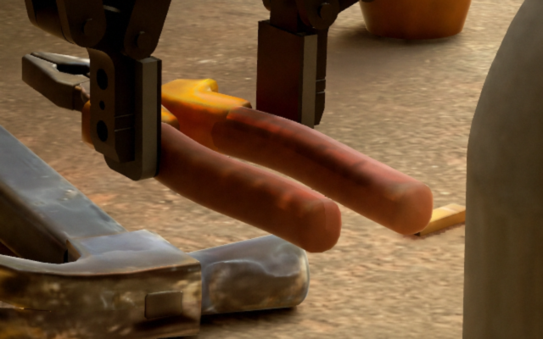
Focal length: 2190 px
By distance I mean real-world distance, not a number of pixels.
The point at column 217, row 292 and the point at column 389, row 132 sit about 25.9 centimetres from each other.
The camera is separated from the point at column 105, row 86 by 64.6 centimetres.
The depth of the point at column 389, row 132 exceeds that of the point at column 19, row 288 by 26.3 centimetres.
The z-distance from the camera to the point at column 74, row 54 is 115.8 centimetres.
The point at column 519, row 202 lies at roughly 23.6 centimetres from the camera.
